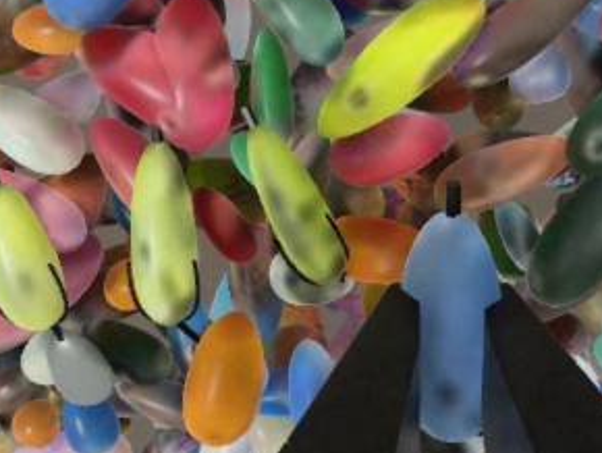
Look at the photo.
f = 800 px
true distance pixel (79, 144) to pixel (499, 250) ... 0.091 m
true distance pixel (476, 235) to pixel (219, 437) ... 0.087 m
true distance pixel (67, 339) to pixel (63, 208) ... 0.028 m
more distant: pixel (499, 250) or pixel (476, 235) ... pixel (499, 250)
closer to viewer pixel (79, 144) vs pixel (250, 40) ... pixel (79, 144)
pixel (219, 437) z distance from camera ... 0.166 m
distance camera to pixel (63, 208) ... 0.168 m
